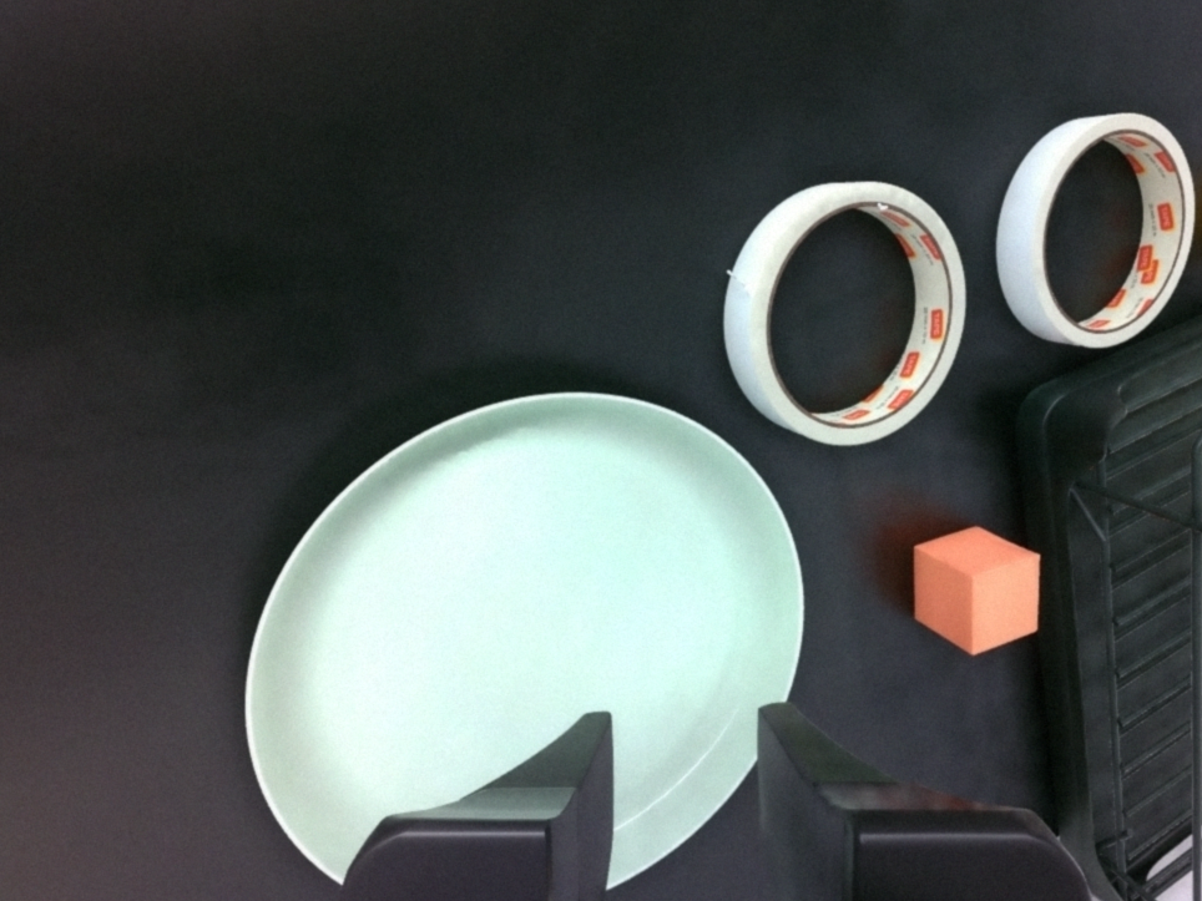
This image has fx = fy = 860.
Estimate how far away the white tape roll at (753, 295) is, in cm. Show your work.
Physical size ≈ 9.0 cm
Opposite edges: (844, 183), (844, 444)
Size in the image = 444 - 183 = 261 px
Distance = focal length × physical size / size in the image = 860 × 9.0 / 261 = 29.7 cm
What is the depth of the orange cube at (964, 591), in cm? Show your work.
Physical size ≈ 4.9 cm
Opposite edges: (915, 591), (1038, 591)
Size in the image = 1038 - 915 = 123 px
Distance = focal length × physical size / size in the image = 860 × 4.9 / 123 = 34.3 cm
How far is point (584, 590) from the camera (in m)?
0.298
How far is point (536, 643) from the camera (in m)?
0.295
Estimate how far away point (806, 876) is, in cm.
11.5
